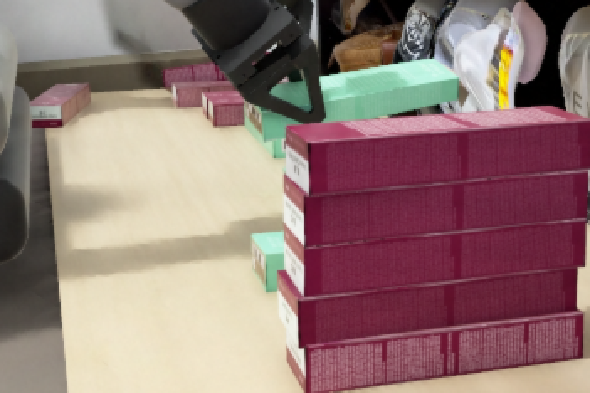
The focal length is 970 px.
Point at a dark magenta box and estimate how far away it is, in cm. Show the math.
Pixel: (405, 266)
Edges: (284, 260), (586, 255)
Size in the image = √((586 − 284)² + (260 − 255)²) = 302 px
Physical size ≈ 17.9 cm
Depth = focal length × physical size ÷ size in the image = 970 × 17.9 ÷ 302 = 57.5 cm
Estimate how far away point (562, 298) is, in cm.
57.8
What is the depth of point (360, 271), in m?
0.541
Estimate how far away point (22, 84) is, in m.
1.511
